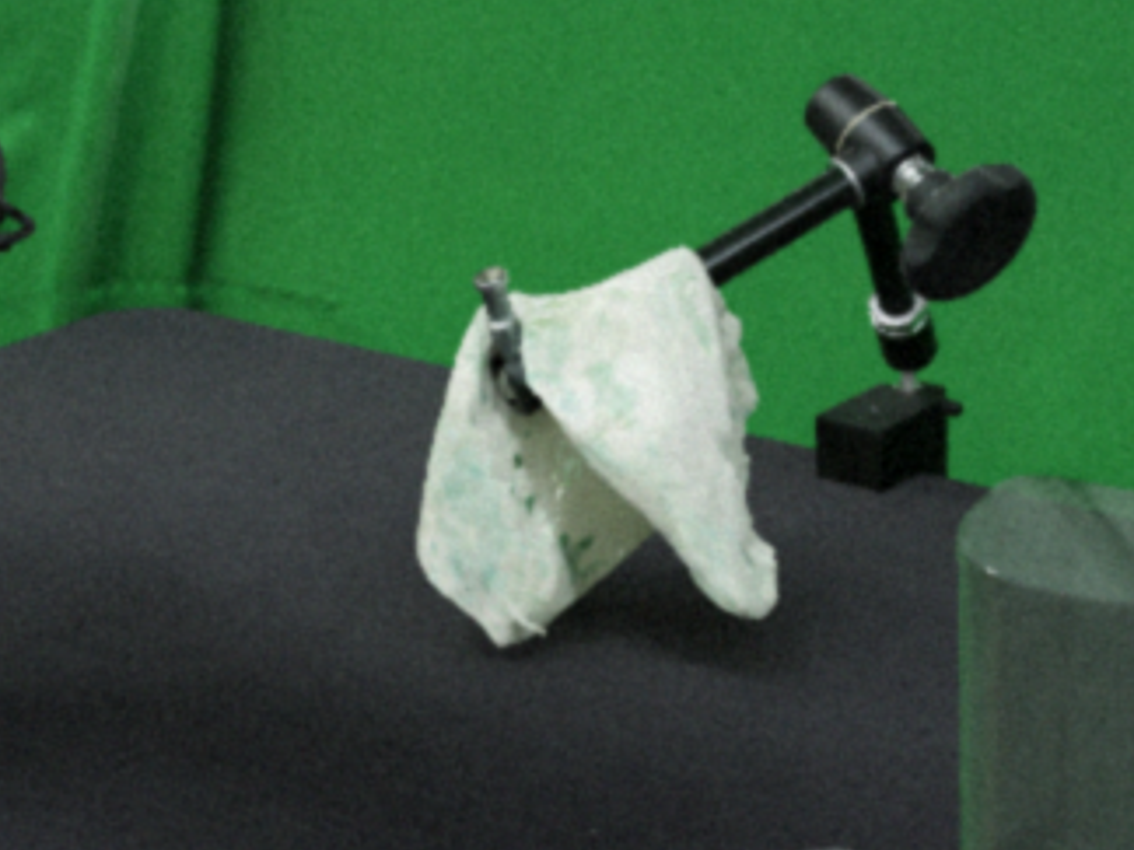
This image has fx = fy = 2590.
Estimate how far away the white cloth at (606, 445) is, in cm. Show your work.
True span ≈ 14.4 cm
Edge pixels: (427, 465), (744, 430)
Span in pixels = √((744 - 427)² + (465 - 430)²) = 319 px
Depth = focal length · true span / span in pixels = 2590 · 14.4 / 319 = 116.9 cm
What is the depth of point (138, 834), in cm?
104.3
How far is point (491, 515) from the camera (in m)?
1.16
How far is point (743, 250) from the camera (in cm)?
117.9
